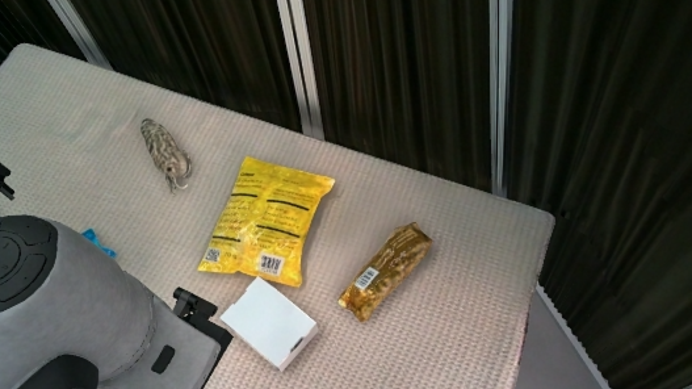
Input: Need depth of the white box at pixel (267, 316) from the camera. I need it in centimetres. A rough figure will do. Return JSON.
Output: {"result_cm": 95}
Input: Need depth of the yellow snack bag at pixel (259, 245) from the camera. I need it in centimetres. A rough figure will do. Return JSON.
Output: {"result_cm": 100}
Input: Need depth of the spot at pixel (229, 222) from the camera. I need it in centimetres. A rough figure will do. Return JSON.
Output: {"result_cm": 103}
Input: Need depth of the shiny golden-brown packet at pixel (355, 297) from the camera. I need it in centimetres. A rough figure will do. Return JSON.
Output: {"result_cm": 96}
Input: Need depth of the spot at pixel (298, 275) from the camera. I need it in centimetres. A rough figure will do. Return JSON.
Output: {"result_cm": 101}
